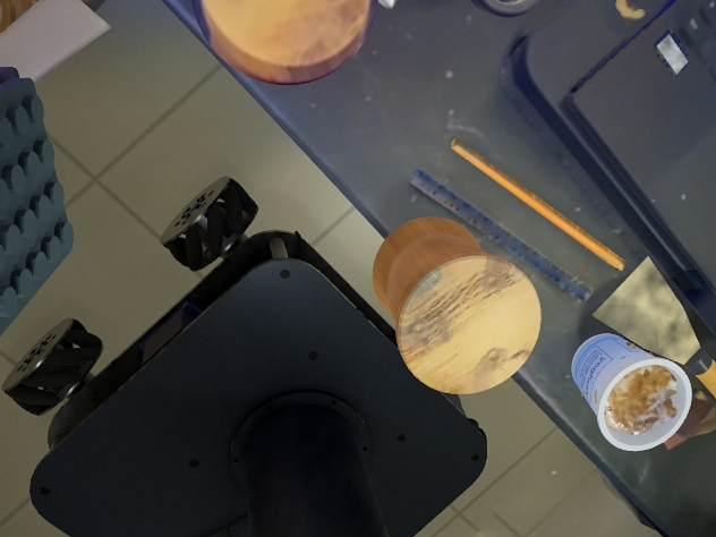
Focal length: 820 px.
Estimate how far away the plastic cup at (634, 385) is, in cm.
63.2
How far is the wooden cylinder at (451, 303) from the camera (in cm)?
49.6
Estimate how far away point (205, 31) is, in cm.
42.0
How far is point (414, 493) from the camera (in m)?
1.225
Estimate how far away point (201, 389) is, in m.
1.086
